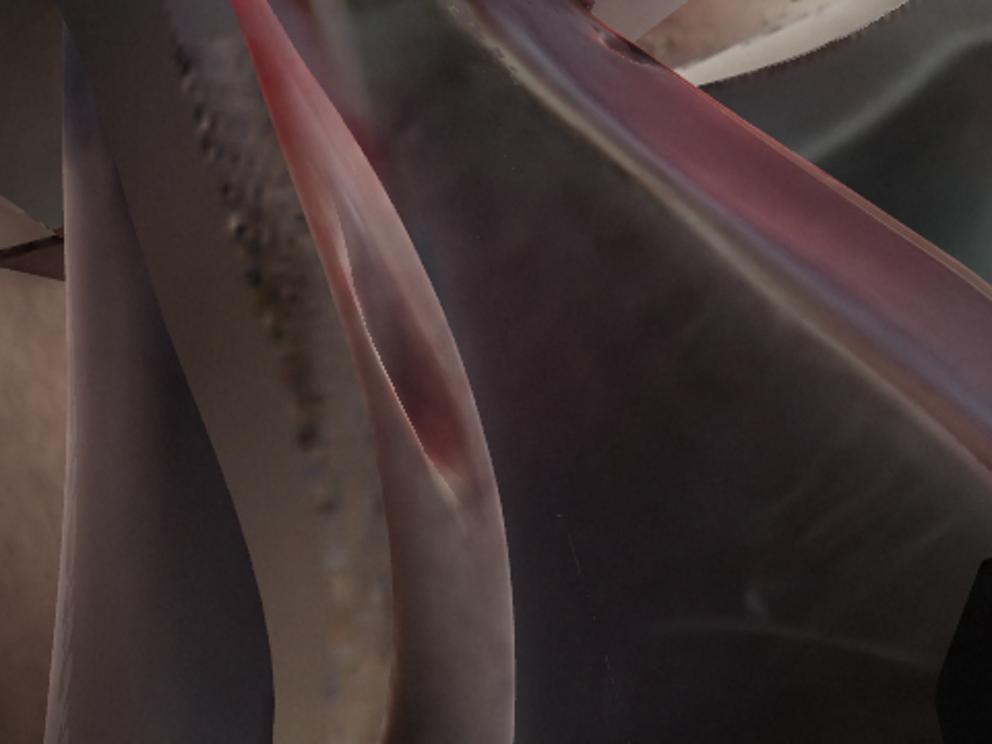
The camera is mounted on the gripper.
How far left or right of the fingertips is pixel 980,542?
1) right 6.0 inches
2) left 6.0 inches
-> 1)
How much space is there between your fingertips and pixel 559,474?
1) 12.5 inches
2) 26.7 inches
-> 1)
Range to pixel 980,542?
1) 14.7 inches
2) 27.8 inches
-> 1)
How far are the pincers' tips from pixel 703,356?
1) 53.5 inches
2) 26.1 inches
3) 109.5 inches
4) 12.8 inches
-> 4)
